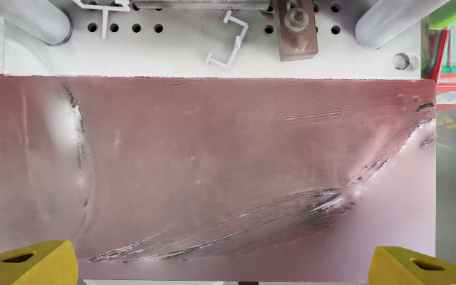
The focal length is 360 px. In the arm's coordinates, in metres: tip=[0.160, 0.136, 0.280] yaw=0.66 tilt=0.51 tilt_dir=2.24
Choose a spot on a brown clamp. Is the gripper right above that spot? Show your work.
Brown clamp: at (296, 33)
Going straight down, the gripper lands at: (227, 172)
Gap right in the image: about 0.070 m
Gap up in the image: about 0.151 m
Image right, in the arm's axes = (cos(yaw), sin(yaw)) = (cos(0.66), sin(0.66)) = (0.790, 0.613)
Image up, in the arm's axes = (-sin(yaw), cos(yaw)) = (-0.613, 0.790)
Move = gap right * image right + gap up * image up = 0.070 * (0.790, 0.613) + 0.151 * (-0.613, 0.790) = (-0.037, 0.162) m
New position = tip + move = (0.160, 0.136) + (-0.037, 0.162) = (0.123, 0.298) m
Distance to move = sqrt((-0.037)^2 + 0.162^2) = 0.166 m
Lined up (within 0.02 m)? 0.166 >= 0.02, so no
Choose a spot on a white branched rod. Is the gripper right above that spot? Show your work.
White branched rod: at (100, 7)
Going straight down, the gripper lands at: (227, 172)
Gap right in the image: about -0.145 m
Gap up in the image: about 0.183 m
Image right, in the arm's axes = (cos(yaw), sin(yaw)) = (cos(0.66), sin(0.66)) = (0.790, 0.613)
Image up, in the arm's axes = (-sin(yaw), cos(yaw)) = (-0.613, 0.790)
Move = gap right * image right + gap up * image up = -0.145 * (0.790, 0.613) + 0.183 * (-0.613, 0.790) = (-0.227, 0.056) m
New position = tip + move = (0.160, 0.136) + (-0.227, 0.056) = (-0.067, 0.192) m
Distance to move = sqrt((-0.227)^2 + 0.056^2) = 0.234 m
Lined up (within 0.02 m)? 0.234 >= 0.02, so no
